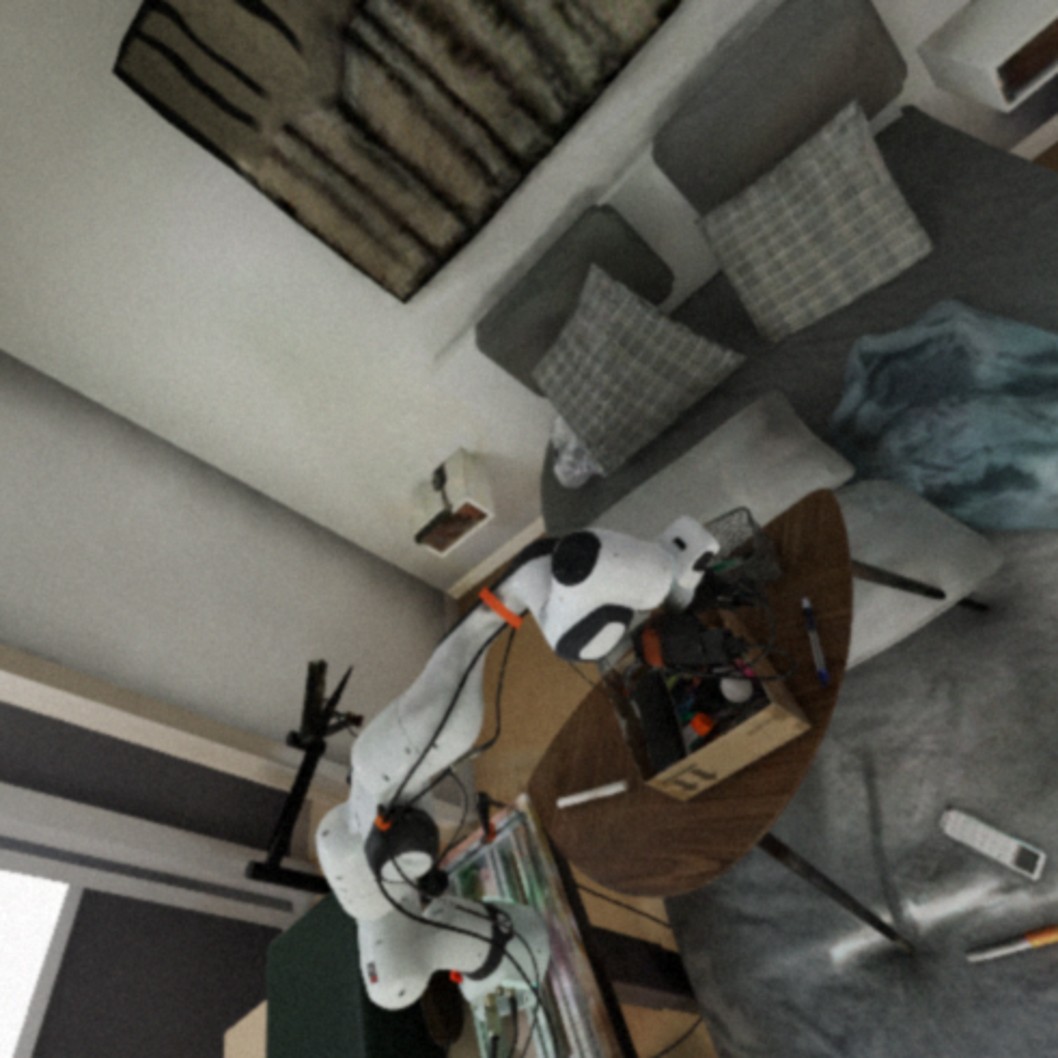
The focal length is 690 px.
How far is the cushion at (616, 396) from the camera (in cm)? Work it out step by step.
True size: about 47.0 cm
Edge pixels: (584, 449), (667, 315)
Size in pixels = sqrt((667 - 584)^2 + (449 - 315)^2) = 158 px
Depth = focal length * true size / size in pixels = 690 * 47.0 / 158 = 205.3 cm
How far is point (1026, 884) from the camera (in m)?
1.090
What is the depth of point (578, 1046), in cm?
117.8
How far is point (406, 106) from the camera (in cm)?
205.1
